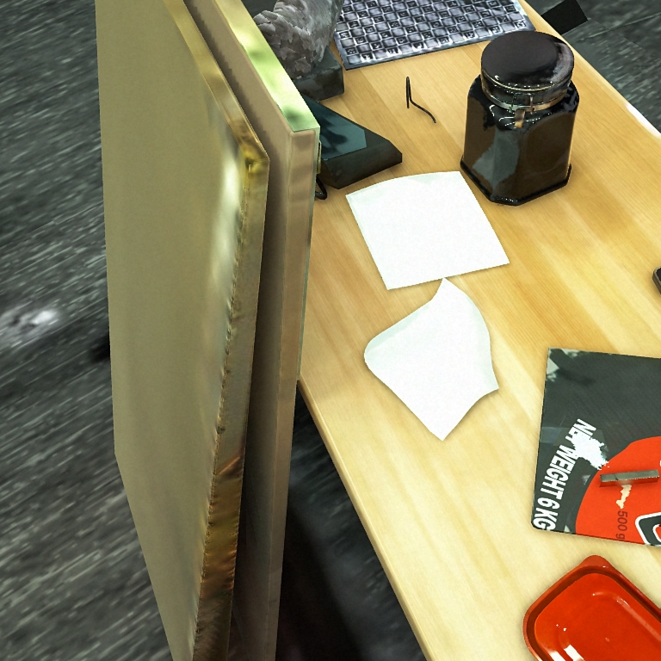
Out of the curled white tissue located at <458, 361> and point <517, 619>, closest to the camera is point <517, 619>.
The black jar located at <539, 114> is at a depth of 1.023 m.
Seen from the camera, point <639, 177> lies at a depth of 1.131 m.
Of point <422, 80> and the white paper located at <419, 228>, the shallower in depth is the white paper located at <419, 228>.
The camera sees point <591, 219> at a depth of 1.095 m.
